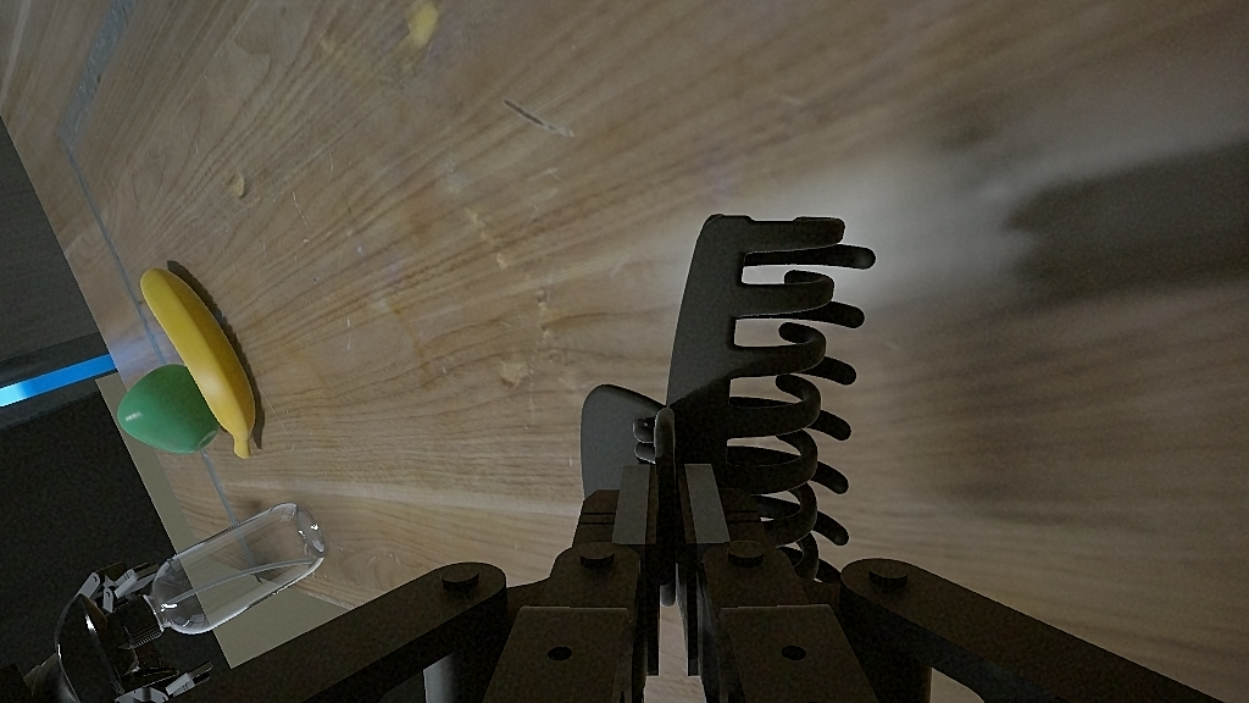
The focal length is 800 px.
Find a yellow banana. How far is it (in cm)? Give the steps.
Location: (215, 355)
Edge pixels: (156, 267), (251, 430)
Apparent size = sqrt((251 - 156)^2 + (430 - 267)^2) = 189 px
Real size: about 15.2 cm
Distance from the camera = focal length * real size / apparent size = 800 * 15.2 / 189 = 64.3 cm
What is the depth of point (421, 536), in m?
0.50
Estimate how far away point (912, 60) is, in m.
0.19
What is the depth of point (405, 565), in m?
0.54
